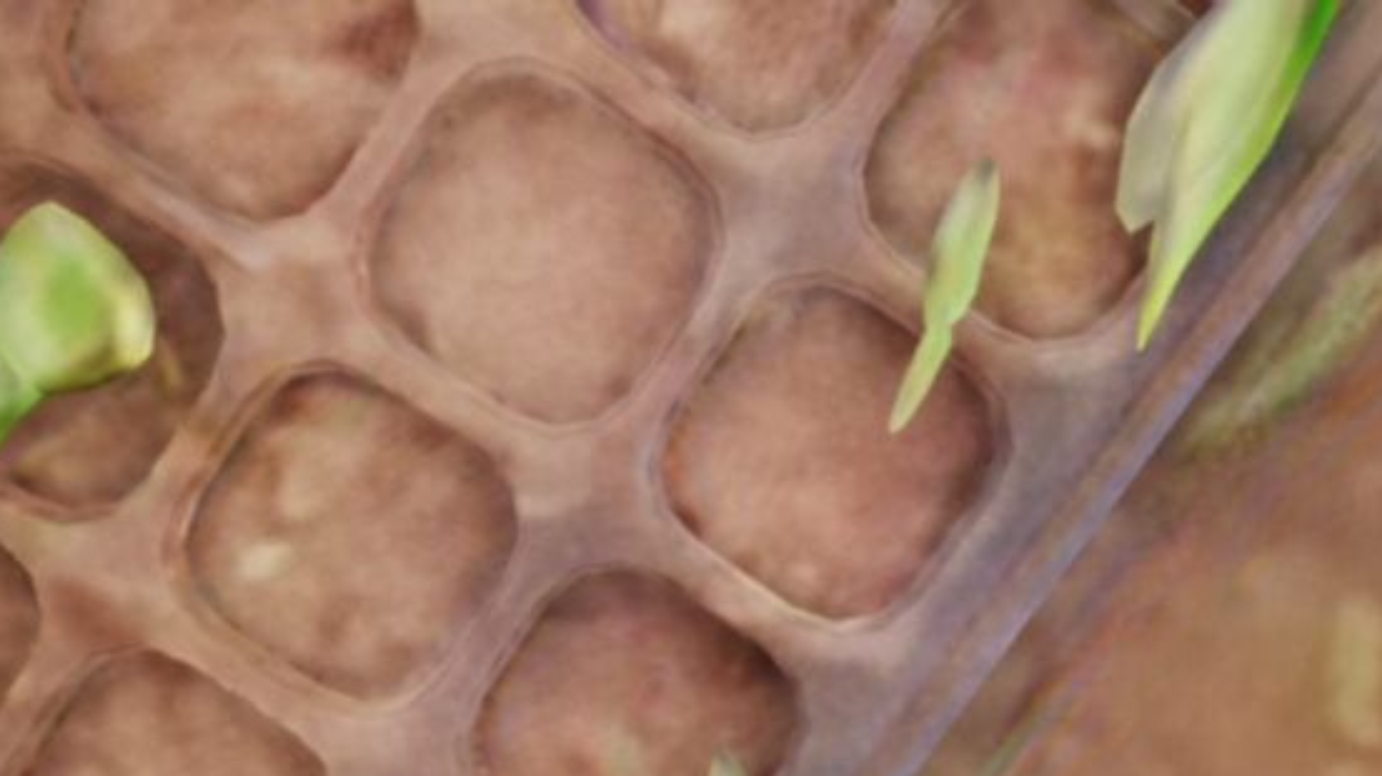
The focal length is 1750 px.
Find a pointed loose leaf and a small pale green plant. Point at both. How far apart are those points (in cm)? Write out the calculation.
Pointed loose leaf: at (1170, 143), depth ≈ 20.2 cm
Small pale green plant: at (58, 301), depth ≈ 20.1 cm
Offset across the image ≈ 12.9 cm
Depth offset = 20.2 − 20.1 = 0.1 cm
Straight-line distance = √(offset across the image² + depth offset²) = √(12.9² + 0.1²) = 12.9 cm
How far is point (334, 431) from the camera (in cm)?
21.3
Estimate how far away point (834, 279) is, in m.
0.208
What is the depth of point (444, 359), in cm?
21.3
